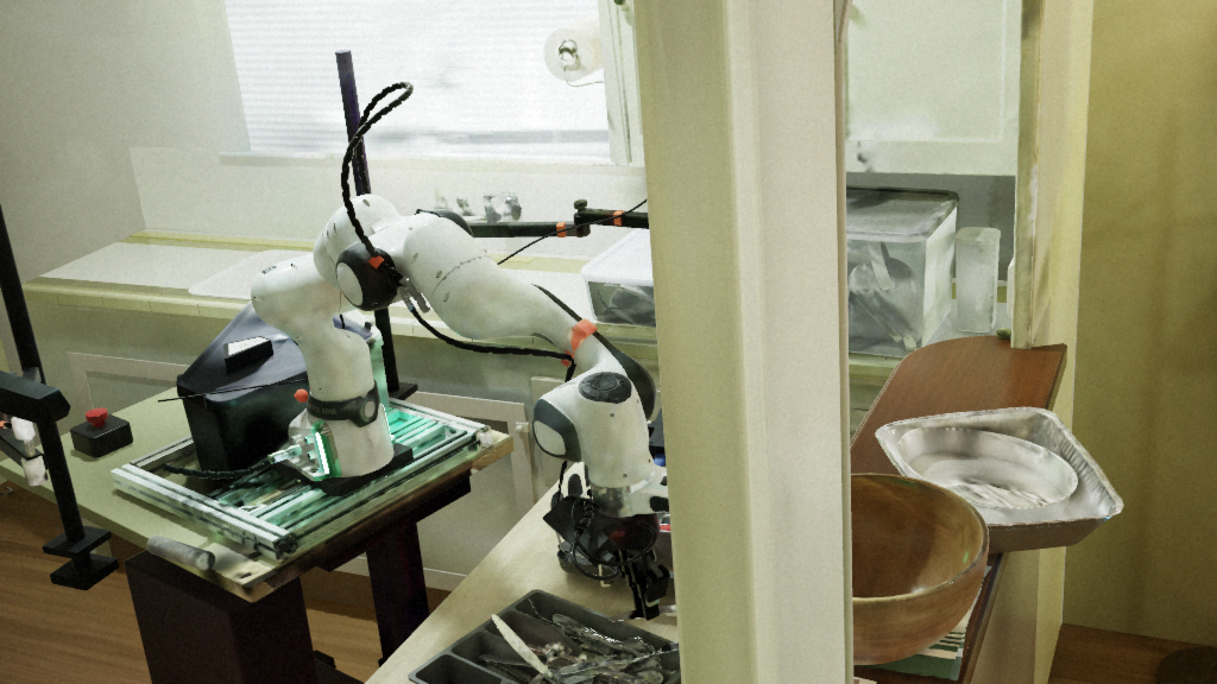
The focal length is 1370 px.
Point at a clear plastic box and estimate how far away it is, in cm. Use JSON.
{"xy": [642, 309], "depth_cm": 305.0}
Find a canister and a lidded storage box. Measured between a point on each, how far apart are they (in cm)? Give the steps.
Canister: pixel (983, 292), depth ≈ 286.7 cm
Lidded storage box: pixel (876, 220), depth ≈ 279.8 cm
Gap in the image plane ≈ 27.8 cm
Depth gap = 286.7 − 279.8 = 6.9 cm
Total distance = √(gap in the image plane² + depth gap²) = √(27.8² + 6.9²) = 28.6 cm
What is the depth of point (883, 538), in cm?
170.1
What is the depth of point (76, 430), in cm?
268.7
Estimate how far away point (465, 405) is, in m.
3.281
